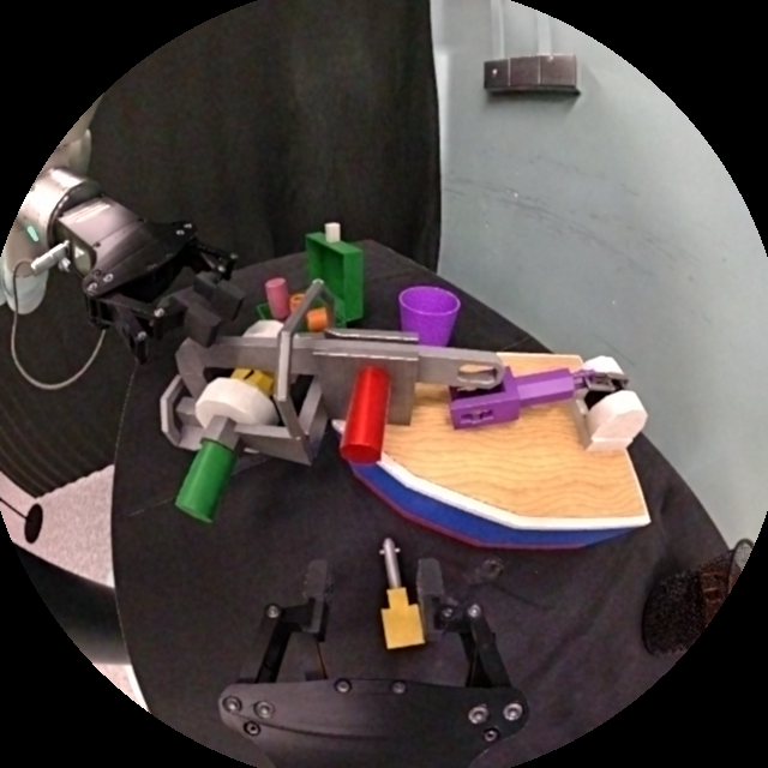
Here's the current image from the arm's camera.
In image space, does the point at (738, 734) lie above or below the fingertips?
The point at (738, 734) appears below the fingertips in the image.
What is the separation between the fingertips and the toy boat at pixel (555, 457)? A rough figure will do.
5 inches.
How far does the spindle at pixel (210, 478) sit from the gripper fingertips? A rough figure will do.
approx 3 inches
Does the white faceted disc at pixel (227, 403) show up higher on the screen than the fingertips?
Yes.
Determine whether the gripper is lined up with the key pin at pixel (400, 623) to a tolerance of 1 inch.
No.
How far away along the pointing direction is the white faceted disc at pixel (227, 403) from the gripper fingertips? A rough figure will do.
Estimated 2 inches.
